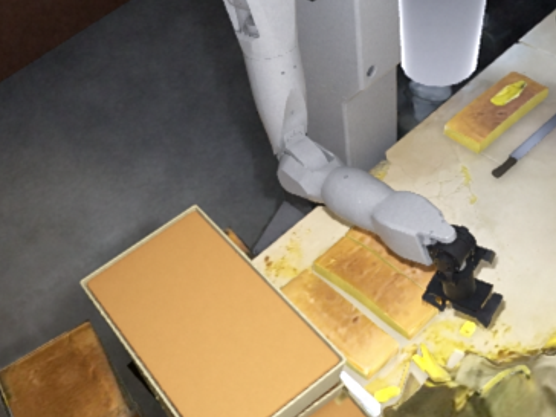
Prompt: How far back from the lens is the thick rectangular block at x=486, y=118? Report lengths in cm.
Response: Looks like 176 cm.

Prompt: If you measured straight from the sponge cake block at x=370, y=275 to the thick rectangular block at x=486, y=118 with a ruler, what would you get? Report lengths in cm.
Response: 54 cm

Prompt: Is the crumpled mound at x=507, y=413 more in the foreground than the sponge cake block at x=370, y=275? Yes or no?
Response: Yes.

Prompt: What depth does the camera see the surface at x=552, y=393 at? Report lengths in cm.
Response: Its depth is about 126 cm.

